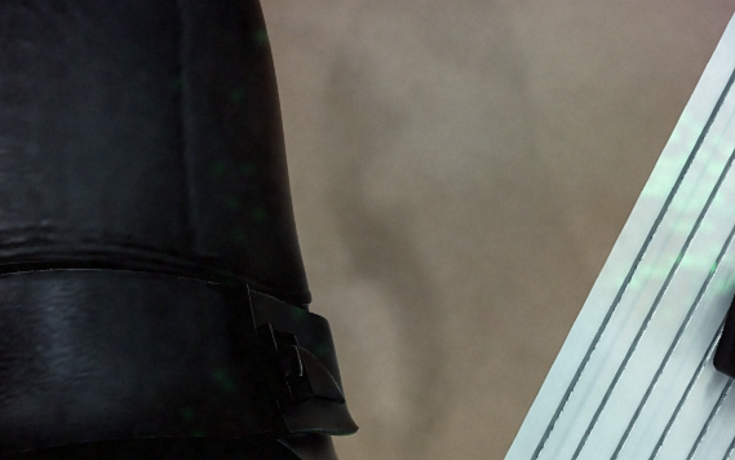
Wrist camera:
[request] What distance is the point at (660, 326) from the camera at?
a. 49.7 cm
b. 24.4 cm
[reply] a
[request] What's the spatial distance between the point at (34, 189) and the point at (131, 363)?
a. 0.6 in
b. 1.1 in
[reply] b
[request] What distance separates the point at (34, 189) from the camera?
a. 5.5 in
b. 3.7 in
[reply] b
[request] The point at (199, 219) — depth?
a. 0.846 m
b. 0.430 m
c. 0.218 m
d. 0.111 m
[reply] d
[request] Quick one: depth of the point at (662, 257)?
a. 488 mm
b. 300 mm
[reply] a
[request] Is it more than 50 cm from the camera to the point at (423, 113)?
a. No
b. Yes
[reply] a
